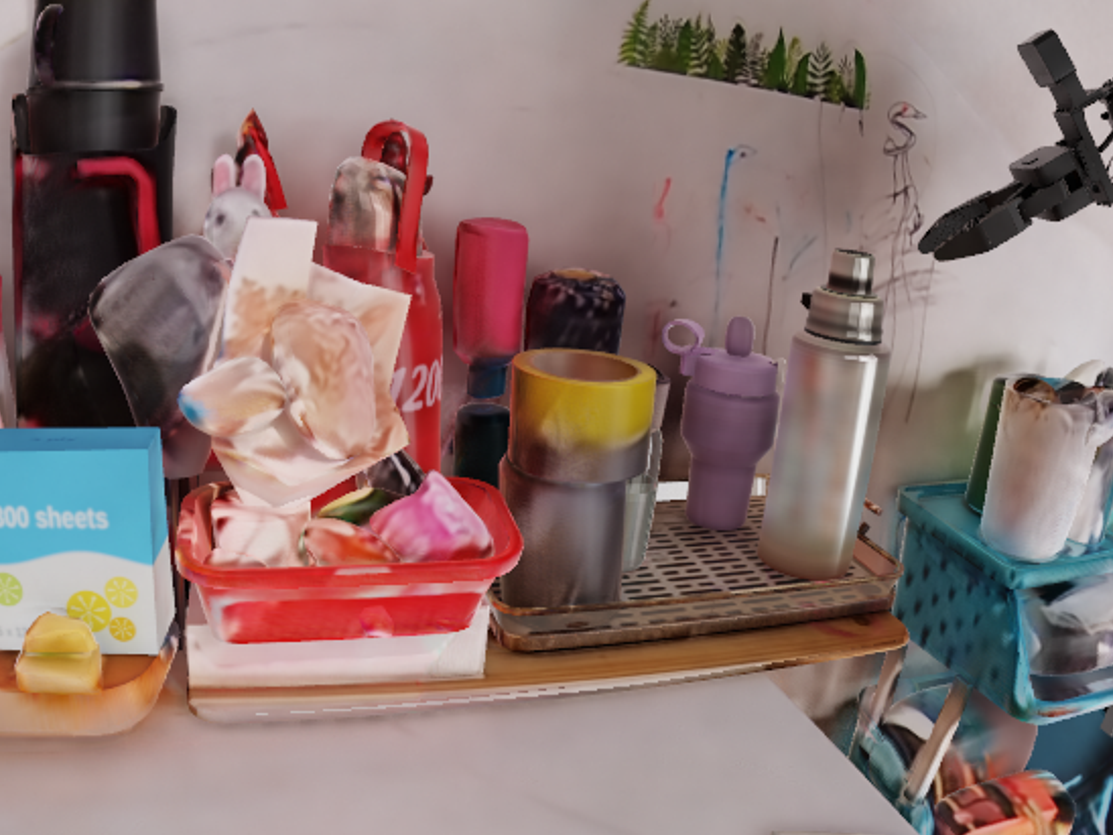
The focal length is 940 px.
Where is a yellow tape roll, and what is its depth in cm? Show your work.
Location: (571, 413)
Opposite edges: (510, 412), (651, 419)
Size in the image = sqrt((651 - 510)^2 + (419 - 412)^2) = 141 px
Physical size: about 10.0 cm
Depth = focal length * physical size / size in the image = 940 * 10.0 / 141 = 66.7 cm
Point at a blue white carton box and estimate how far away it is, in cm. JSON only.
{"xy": [104, 539], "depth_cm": 55.0}
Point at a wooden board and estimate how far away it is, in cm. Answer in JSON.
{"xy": [648, 663], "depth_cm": 65.8}
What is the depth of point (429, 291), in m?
0.66
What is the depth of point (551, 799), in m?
0.52
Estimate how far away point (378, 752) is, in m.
0.56
